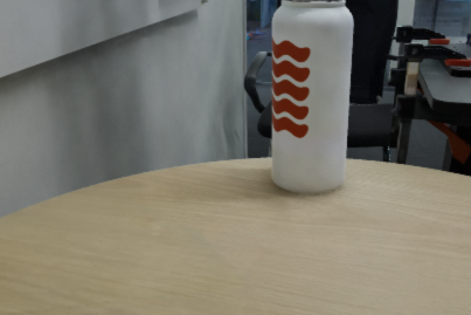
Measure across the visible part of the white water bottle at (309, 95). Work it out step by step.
Actual size ≈ 8.7 cm
Opposite edges: (272, 95), (349, 95)
Size in the image = 349 - 272 = 77 px
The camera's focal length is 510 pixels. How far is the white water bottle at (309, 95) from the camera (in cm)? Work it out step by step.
Distance = focal length * actual size / size in the image = 510 * 8.7 / 77 = 57.6 cm
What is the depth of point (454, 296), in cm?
41.7
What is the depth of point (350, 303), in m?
0.408
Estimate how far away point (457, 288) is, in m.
0.428
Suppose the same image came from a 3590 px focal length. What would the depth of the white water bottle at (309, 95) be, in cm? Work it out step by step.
Distance = focal length * actual size / size in the image = 3590 * 8.7 / 77 = 405.6 cm
